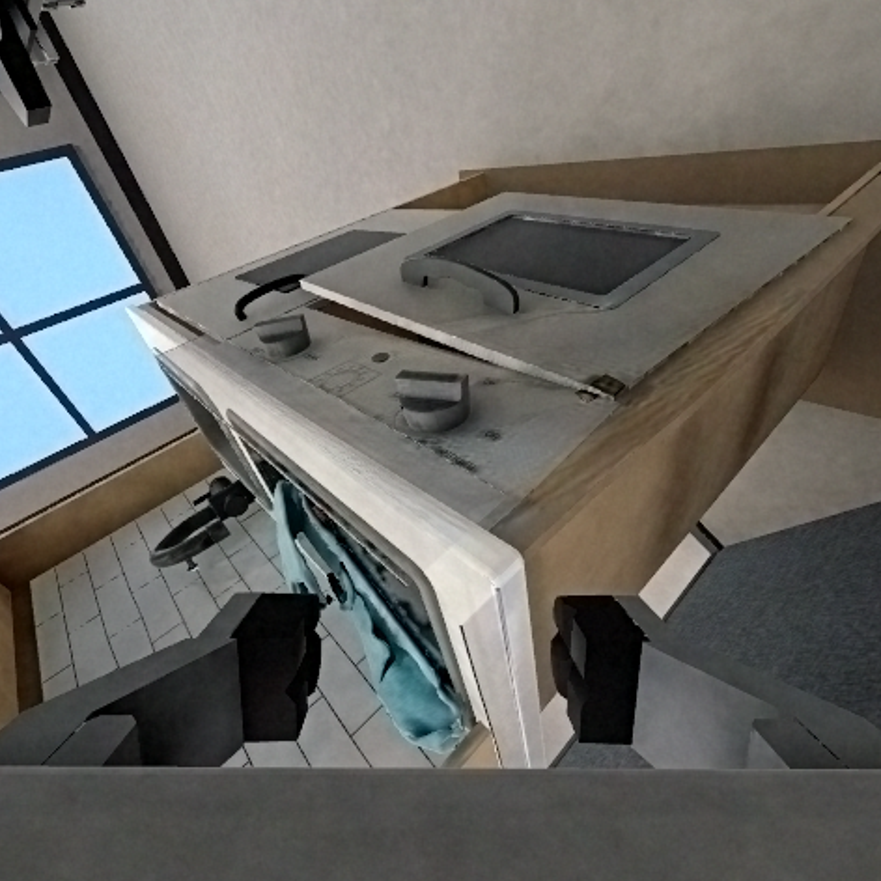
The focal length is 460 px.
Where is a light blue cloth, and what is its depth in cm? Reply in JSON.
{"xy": [411, 678], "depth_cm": 32.4}
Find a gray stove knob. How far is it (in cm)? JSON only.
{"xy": [428, 409], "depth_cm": 24.0}
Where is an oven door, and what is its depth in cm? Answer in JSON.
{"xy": [609, 279], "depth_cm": 34.8}
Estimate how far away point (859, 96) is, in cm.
48.9
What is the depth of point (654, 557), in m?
0.433
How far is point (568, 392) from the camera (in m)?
0.252
